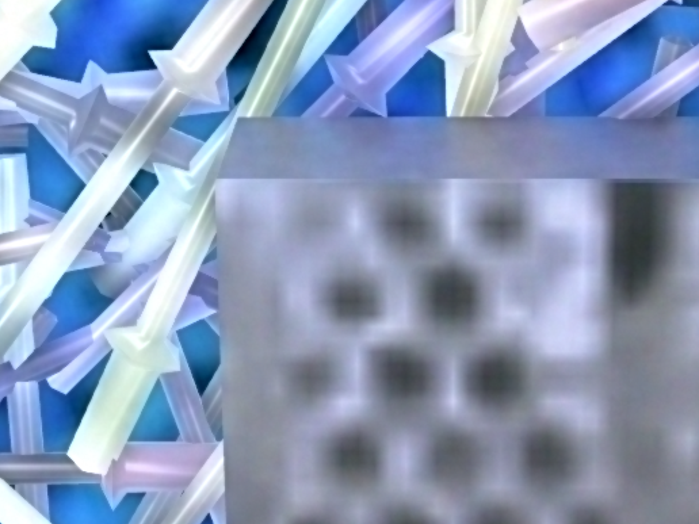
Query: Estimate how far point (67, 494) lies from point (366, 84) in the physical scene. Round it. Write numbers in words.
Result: Three centimetres
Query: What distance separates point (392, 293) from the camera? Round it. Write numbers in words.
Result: Ten centimetres
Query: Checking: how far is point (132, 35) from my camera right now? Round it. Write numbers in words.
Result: Twelve centimetres
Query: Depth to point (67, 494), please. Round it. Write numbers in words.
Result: Thirteen centimetres
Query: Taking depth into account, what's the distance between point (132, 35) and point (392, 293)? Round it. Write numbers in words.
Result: Three centimetres
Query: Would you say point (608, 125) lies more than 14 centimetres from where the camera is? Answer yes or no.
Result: No
